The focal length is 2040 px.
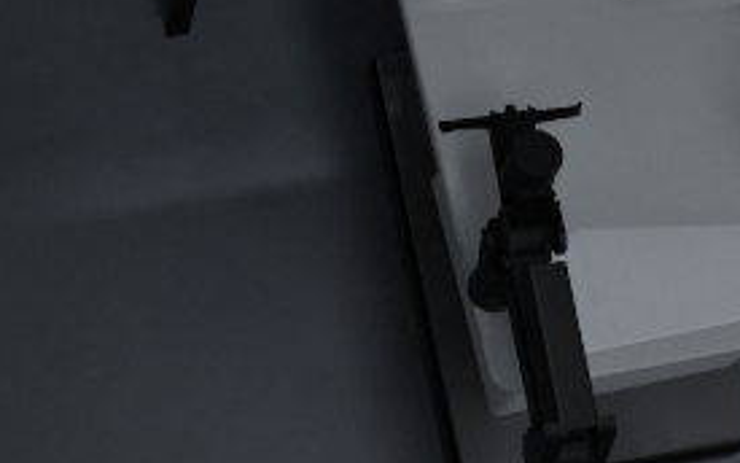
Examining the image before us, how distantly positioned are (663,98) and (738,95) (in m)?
0.107

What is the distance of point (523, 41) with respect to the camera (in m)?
2.706

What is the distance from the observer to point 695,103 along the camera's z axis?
2721mm

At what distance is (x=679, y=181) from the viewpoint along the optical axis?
268.6 centimetres

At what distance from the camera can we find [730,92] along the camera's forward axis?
273.4cm

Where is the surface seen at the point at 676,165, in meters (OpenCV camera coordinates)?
(0.407, -0.087, 2.692)

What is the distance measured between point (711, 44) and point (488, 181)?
378mm

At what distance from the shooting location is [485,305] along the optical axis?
2.571 m

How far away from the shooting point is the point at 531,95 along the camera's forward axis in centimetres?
268.7

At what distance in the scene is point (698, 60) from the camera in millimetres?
2739

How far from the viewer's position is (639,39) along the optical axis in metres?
2.734

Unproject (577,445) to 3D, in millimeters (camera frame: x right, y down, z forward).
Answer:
(240, 248, 2361)

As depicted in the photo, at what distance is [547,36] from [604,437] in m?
0.635

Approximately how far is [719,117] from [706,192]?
110 millimetres

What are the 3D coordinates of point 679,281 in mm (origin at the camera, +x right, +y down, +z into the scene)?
(403, 65, 2644)

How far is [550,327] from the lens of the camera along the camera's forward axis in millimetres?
2339

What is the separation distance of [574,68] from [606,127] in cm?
9.1
